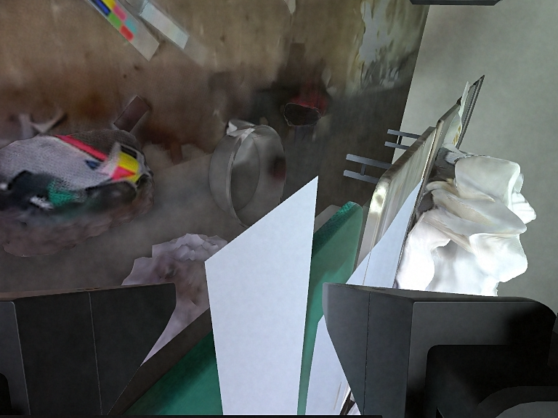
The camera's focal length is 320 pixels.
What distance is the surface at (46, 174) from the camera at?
About 717 mm
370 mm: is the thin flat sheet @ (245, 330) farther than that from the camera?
No
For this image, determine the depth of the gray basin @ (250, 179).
About 1559 mm
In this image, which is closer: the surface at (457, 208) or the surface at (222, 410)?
The surface at (222, 410)
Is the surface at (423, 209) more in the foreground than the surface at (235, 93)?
Yes
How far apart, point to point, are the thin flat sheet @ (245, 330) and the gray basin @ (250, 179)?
About 1414 mm
